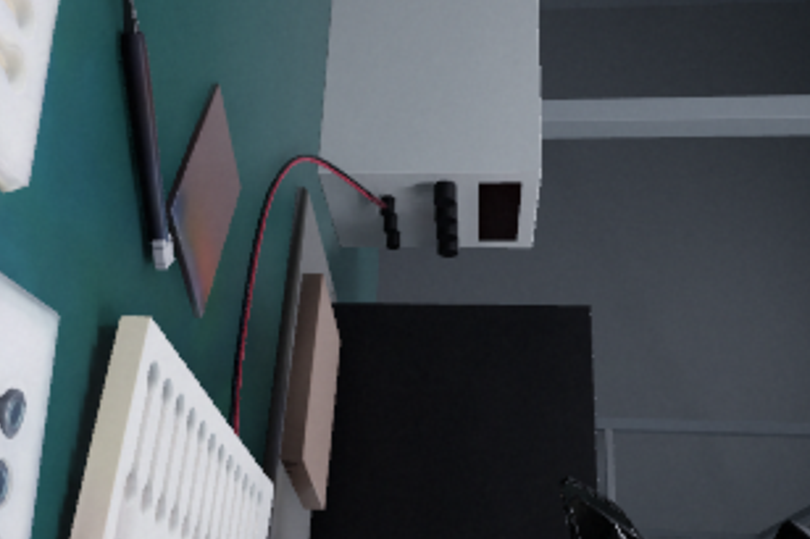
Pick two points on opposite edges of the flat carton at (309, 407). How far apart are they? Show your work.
True size ≈ 14.7 cm
Endpoints: (300, 504), (322, 273)
Apparent size = √((322 - 300)² + (504 - 273)²) = 232 px
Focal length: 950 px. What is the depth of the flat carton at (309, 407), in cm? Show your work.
Distance = focal length · true size / apparent size = 950 · 14.7 / 232 = 60.2 cm
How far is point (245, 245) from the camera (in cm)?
49.6
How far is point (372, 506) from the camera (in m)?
0.643
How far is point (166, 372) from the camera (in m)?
0.322
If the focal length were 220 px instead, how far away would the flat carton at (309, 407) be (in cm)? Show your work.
Distance = focal length · true size / apparent size = 220 · 14.7 / 232 = 13.9 cm
